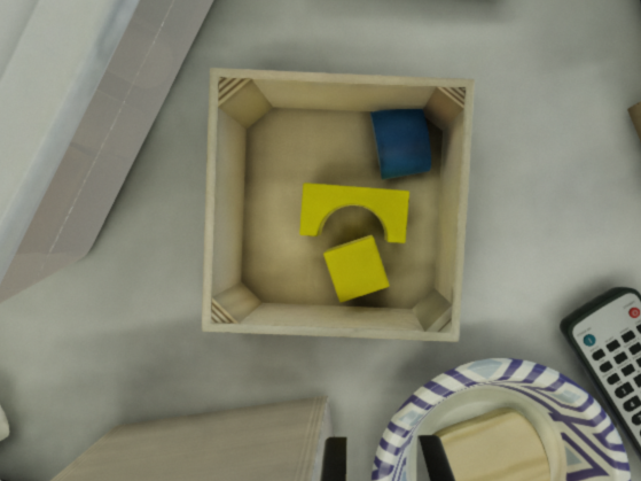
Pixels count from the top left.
The z-distance from the camera to the yellow cube located at (348, 277) is 26.3 cm.
The blue block located at (395, 129) is at a depth of 27.0 cm.
The point at (573, 227) lies at roughly 28.4 cm from the camera.
The distance from the camera to the plastic bin located at (145, 77) comes out to 25.2 cm.
The blue block located at (395, 129) and the yellow cube located at (348, 277) are 9.1 cm apart.
